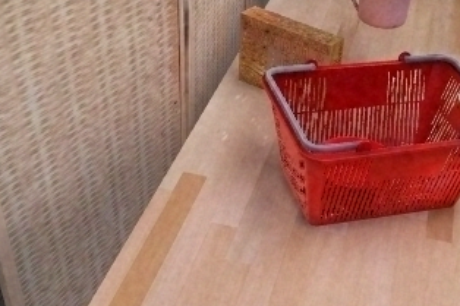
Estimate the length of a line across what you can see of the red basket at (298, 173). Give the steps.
Physical size ≈ 21.4 cm
Edges: (381, 61), (403, 213)
Size in pixels = √((403 - 381)² + (213 - 61)²) = 154 px
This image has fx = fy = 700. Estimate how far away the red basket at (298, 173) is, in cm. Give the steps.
Depth = focal length × physical size / size in pixels = 700 × 21.4 / 154 = 97.3 cm
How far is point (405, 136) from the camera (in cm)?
103.6
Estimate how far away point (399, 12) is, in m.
1.039
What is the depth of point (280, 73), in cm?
92.8
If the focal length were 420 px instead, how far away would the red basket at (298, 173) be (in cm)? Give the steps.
Depth = focal length × physical size / size in pixels = 420 × 21.4 / 154 = 58.4 cm
